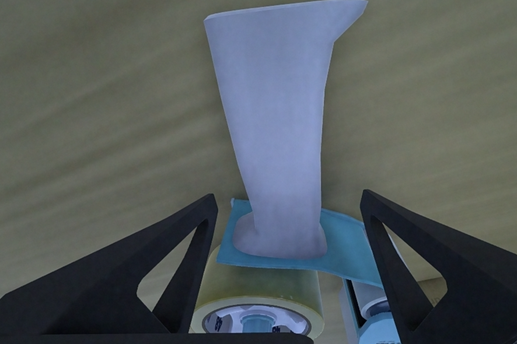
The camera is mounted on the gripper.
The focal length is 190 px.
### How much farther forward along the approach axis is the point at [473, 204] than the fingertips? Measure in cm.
Looks like 2.3 centimetres.

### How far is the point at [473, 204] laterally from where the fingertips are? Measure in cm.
My estimate is 14.2 centimetres to the right.

